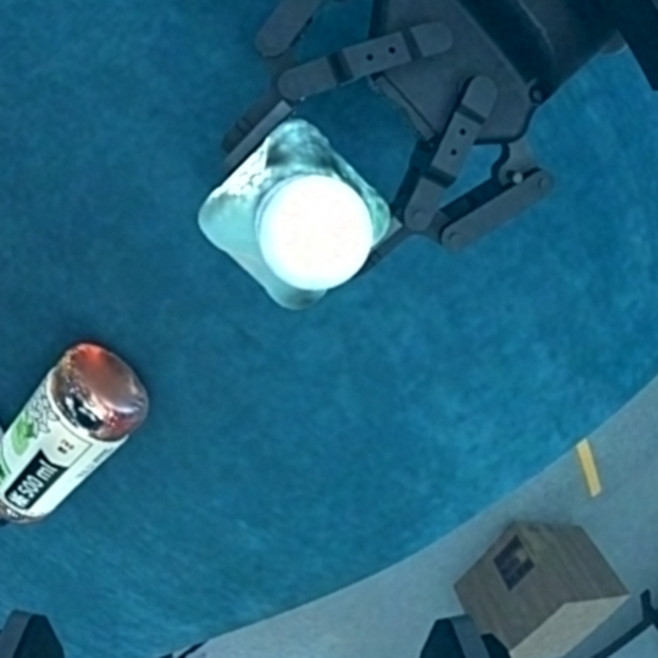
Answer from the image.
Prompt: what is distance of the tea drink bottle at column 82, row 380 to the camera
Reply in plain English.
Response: The tea drink bottle at column 82, row 380 sits about 0.233 metres away.

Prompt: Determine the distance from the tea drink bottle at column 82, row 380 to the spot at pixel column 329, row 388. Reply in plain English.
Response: About 0.169 metres apart.

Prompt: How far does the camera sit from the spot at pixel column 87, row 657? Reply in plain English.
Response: 0.428 metres, roughly.

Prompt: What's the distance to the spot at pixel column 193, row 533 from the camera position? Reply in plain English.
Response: The spot at pixel column 193, row 533 sits about 0.358 metres away.

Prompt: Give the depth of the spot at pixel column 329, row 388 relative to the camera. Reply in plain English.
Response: Estimated at 0.324 metres.

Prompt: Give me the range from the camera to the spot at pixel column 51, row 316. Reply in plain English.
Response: I'd estimate 0.268 metres.

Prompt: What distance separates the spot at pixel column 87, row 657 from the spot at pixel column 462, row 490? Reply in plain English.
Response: Roughly 0.526 metres.

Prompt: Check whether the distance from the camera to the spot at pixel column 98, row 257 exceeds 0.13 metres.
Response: Yep

